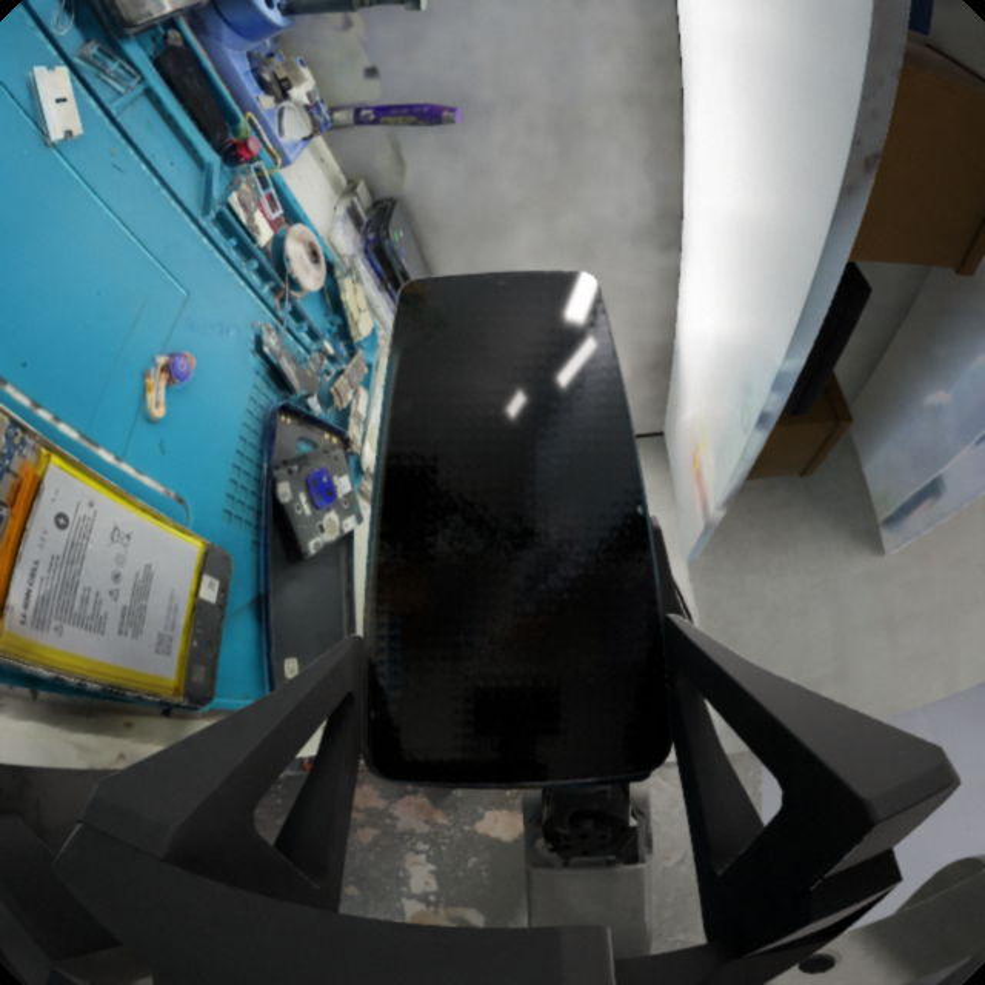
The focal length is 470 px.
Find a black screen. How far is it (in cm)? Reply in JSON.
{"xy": [539, 471], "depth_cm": 12.8}
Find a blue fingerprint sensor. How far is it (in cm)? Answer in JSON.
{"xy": [179, 373], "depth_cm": 17.3}
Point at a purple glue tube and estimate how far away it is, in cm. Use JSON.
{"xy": [437, 116], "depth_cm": 24.6}
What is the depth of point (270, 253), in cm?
24.5
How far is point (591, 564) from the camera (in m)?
0.116
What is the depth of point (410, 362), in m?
0.147
